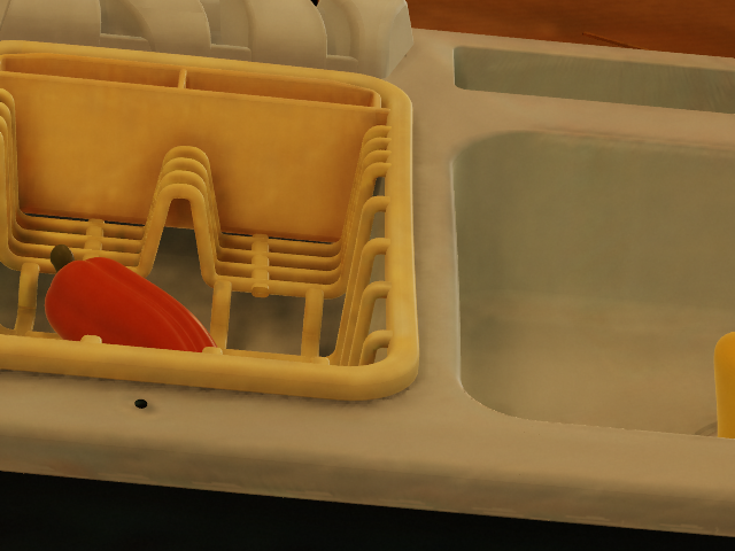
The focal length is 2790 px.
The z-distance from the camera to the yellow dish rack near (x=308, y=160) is 80.5 centimetres.
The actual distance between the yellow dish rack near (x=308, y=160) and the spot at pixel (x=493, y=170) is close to 5.5 centimetres.
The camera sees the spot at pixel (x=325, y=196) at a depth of 80.8 centimetres.
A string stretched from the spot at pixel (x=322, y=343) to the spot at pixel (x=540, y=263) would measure 7.7 centimetres.
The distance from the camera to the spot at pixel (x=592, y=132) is 81.5 centimetres.
